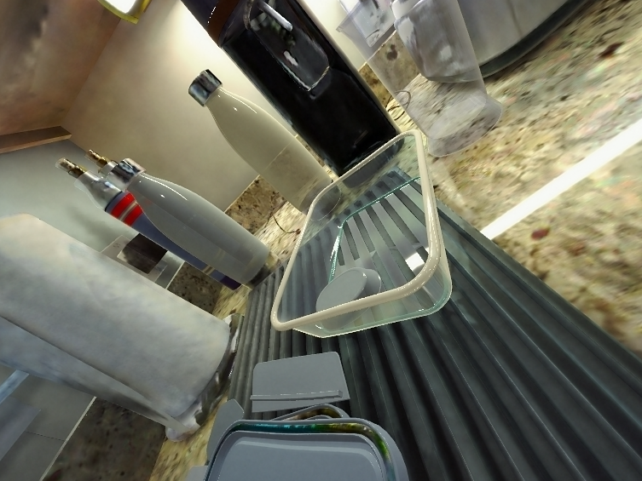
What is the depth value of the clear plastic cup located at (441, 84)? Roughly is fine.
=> 26 cm
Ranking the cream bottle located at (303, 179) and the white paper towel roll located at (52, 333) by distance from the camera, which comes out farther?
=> the cream bottle
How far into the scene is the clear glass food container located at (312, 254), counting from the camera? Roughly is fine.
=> 30 cm
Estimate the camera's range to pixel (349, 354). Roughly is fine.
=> 21 cm
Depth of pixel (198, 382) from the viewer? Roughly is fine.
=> 34 cm
